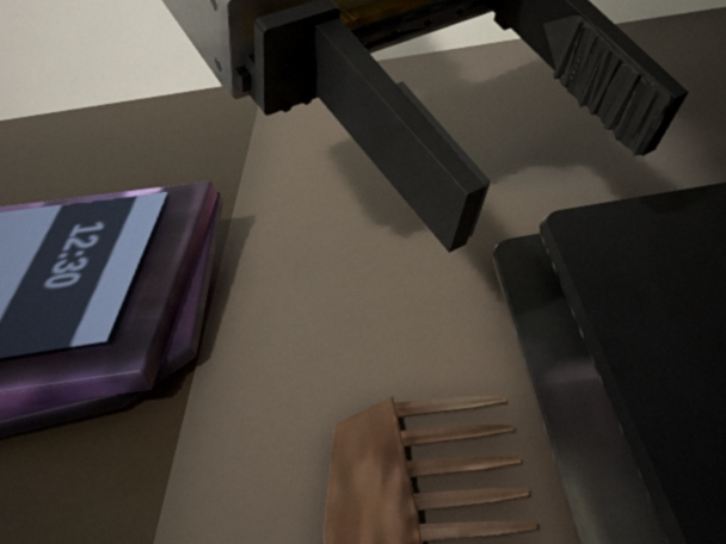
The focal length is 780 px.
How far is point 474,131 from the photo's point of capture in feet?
1.462

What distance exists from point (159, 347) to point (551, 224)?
0.163 metres

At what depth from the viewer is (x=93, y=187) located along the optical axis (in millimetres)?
472

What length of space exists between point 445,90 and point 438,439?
290mm

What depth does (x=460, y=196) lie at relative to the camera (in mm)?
214

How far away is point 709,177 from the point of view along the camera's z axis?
1.206 ft

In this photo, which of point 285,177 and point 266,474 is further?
point 285,177

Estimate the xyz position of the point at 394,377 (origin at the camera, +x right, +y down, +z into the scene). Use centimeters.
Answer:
(1.2, 3.9, 30.0)

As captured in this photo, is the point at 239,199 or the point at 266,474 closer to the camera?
the point at 266,474

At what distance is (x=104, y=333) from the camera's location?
30.8 cm

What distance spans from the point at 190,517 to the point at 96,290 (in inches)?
4.25

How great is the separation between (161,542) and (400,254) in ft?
0.524

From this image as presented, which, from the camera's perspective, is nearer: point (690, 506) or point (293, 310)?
point (690, 506)

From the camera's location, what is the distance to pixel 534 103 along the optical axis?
46.2 cm

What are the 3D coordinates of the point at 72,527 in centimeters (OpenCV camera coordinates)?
(-9.6, 8.4, 27.3)

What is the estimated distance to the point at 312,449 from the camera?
280 millimetres

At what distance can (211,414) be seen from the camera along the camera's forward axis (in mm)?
302
